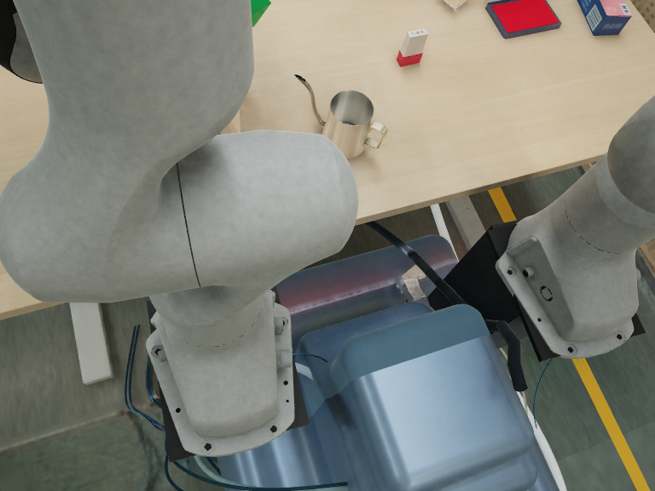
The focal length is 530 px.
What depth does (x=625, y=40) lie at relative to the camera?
1018 millimetres

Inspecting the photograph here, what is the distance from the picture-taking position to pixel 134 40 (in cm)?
22.5

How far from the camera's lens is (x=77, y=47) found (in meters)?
0.228

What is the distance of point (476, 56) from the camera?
0.955m

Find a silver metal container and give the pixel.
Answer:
(344, 119)

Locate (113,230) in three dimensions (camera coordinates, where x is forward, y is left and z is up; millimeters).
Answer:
(312, 125, 9)

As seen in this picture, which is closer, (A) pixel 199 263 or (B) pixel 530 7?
(A) pixel 199 263

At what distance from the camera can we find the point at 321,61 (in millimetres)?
908

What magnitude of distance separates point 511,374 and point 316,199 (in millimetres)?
398

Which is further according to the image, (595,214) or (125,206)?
(595,214)

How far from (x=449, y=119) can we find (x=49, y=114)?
0.709 m

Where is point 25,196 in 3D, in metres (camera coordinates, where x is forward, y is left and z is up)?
(0.326, 0.186, 0.030)

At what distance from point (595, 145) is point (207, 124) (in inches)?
32.34

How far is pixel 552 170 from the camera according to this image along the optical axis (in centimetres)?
88.8

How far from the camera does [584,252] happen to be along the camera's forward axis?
66.7 cm

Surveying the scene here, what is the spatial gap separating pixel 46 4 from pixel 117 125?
0.060 meters

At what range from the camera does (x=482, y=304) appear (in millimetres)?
897

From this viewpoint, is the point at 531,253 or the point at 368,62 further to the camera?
the point at 368,62
